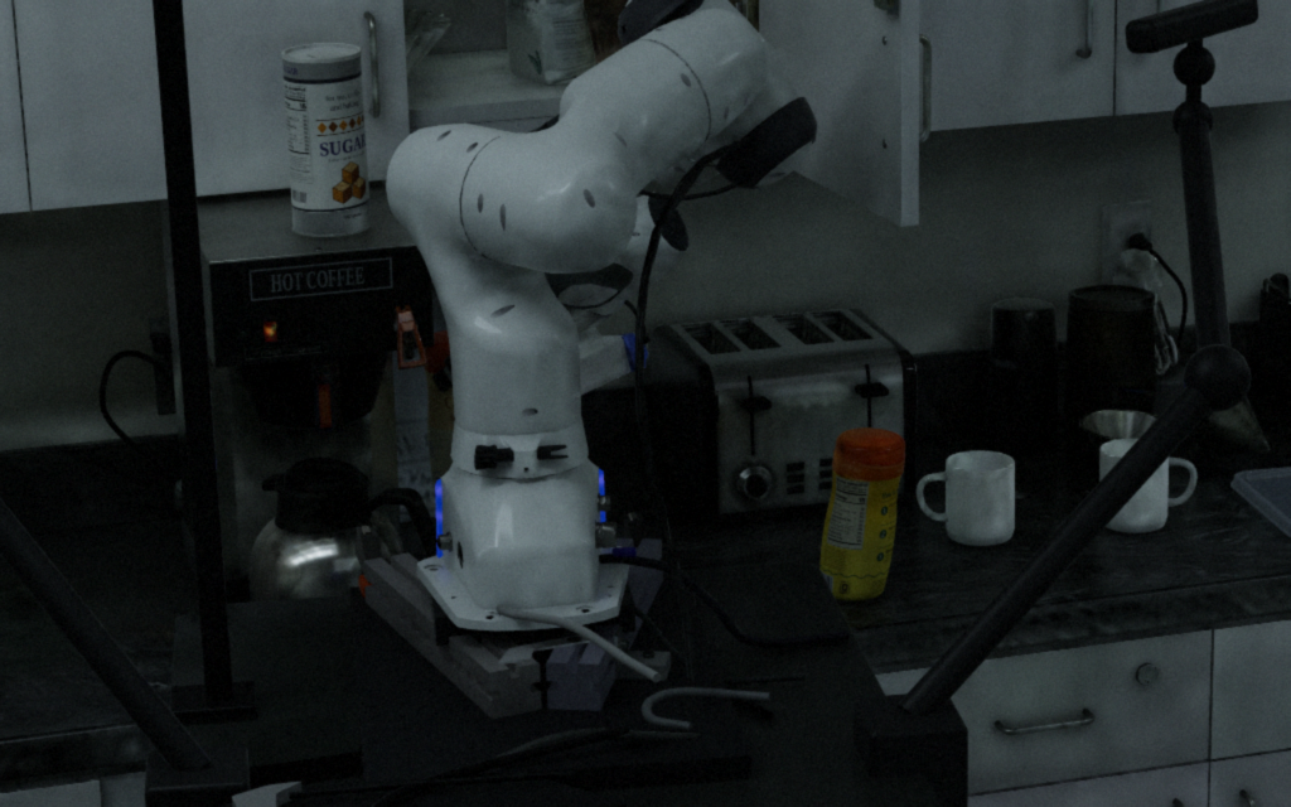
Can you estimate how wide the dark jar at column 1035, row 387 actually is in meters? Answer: Roughly 0.08 m.
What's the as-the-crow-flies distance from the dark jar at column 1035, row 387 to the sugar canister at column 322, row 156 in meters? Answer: Roughly 1.09 m in a straight line.
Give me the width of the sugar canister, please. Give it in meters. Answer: Close to 0.08 m.
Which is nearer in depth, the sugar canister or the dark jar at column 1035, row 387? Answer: I'd say the sugar canister.
